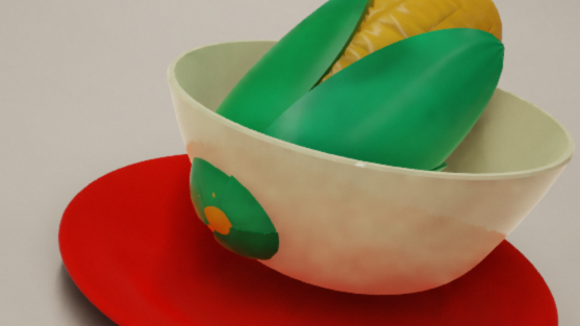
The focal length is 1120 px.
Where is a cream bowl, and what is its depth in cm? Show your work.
Pixel: (482, 191)
Edge pixels: (183, 138), (528, 212)
Apparent size = sqrt((528 - 183)**2 + (212 - 138)**2) = 353 px
Real size ~ 6.4 cm
Distance from the camera = focal length * real size / apparent size = 1120 * 6.4 / 353 = 20.3 cm
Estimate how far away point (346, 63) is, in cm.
21.1
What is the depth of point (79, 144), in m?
0.28
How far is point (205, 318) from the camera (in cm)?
20.8
